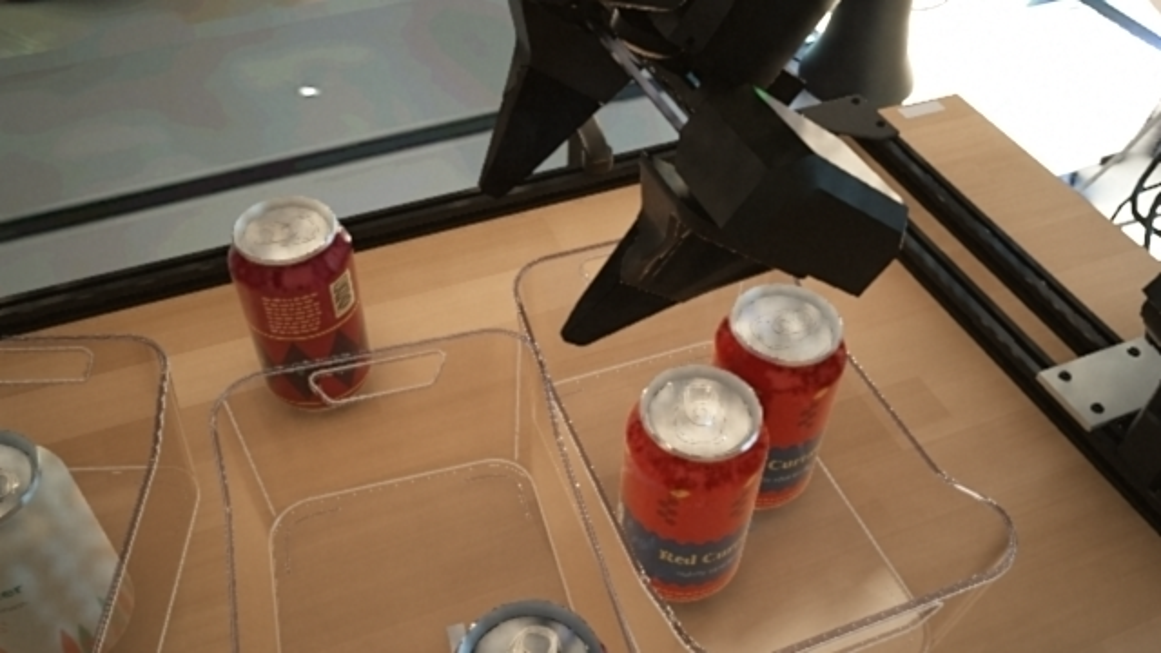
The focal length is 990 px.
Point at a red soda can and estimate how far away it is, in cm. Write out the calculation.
Position in the image: (692, 521)
Edges: (622, 466), (756, 499)
Apparent span = sqrt((756 - 622)^2 + (499 - 466)^2) = 138 px
Real span: about 6.4 cm
Depth = focal length * real span / apparent span = 990 * 6.4 / 138 = 45.9 cm
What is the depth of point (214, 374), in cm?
61.7
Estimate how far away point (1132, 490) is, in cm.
56.2
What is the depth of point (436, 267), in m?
0.691
